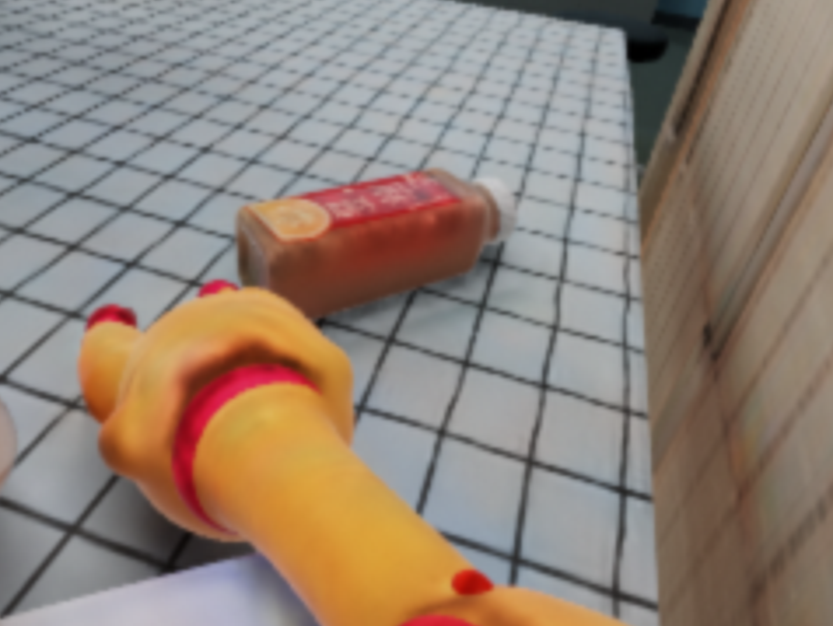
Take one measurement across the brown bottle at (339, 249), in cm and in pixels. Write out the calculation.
True size ~ 15.1 cm
Edges: (238, 270), (500, 218)
Size in the image = sqrt((500 - 238)**2 + (270 - 218)**2) = 267 px
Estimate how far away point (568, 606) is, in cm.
8.1
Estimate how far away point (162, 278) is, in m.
0.361
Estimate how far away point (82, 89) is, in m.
0.557
